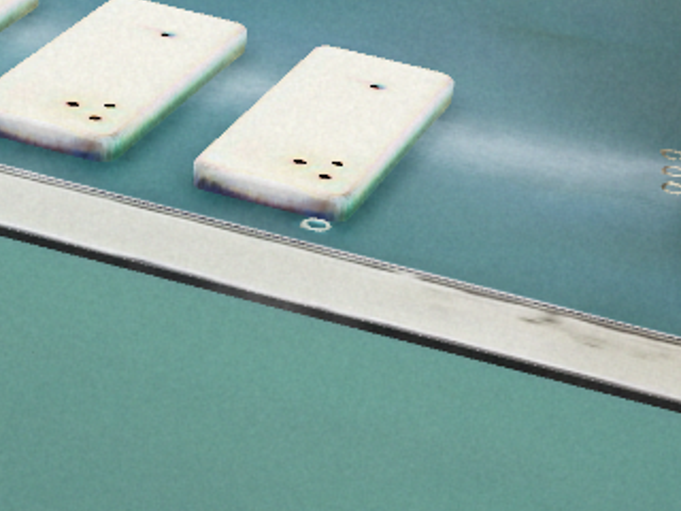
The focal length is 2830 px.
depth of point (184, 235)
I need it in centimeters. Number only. 81.6
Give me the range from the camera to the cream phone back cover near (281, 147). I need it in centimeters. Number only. 86.5
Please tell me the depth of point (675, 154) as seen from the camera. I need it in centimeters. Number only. 92.5
